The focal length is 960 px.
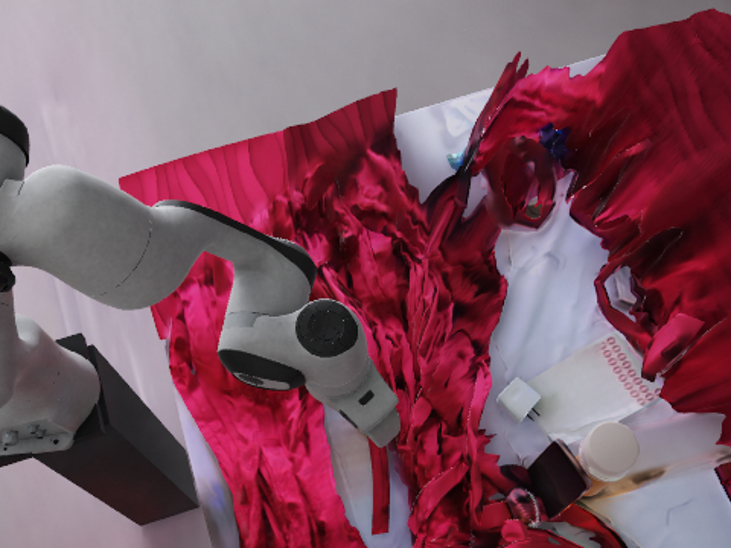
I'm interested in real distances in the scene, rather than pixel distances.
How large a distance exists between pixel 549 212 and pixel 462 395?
14.57 inches

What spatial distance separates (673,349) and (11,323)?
948mm

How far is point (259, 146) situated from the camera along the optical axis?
64.23 inches

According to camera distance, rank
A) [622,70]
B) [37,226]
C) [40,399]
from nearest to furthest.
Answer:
[37,226]
[40,399]
[622,70]

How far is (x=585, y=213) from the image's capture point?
1.602 m

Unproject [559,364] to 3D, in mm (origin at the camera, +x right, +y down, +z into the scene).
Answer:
(307, 143, 1515)

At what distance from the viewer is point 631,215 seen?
1543 millimetres

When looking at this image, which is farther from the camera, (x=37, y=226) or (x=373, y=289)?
(x=373, y=289)

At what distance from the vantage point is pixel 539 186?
5.388 feet

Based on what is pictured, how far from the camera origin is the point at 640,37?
1.712 m

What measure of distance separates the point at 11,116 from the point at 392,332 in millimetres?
737

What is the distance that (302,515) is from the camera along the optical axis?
1373mm

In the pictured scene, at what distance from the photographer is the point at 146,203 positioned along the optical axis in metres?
1.594

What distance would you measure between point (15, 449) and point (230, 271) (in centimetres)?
42.8

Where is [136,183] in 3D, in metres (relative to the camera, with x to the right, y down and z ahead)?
(-0.387, -0.153, 1.610)

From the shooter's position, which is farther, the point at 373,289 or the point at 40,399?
the point at 373,289

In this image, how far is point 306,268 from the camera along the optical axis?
1.173m
